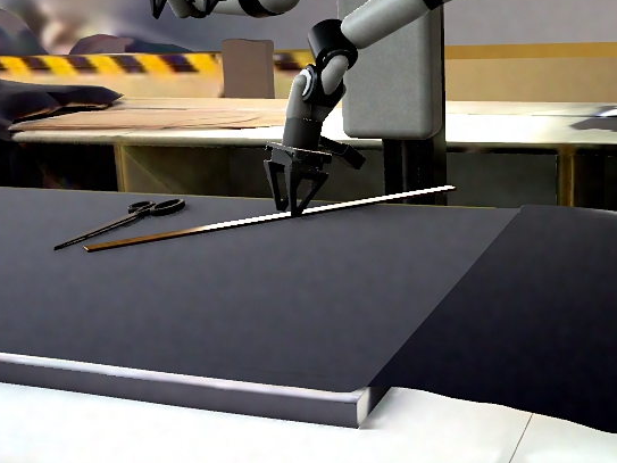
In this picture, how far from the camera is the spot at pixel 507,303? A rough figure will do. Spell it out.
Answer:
one hundred twelve centimetres
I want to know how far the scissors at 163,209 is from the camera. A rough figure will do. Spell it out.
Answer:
one hundred sixty-one centimetres
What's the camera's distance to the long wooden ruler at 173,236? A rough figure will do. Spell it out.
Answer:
one hundred forty-seven centimetres
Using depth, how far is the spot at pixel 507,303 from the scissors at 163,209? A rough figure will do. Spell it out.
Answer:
sixty-seven centimetres
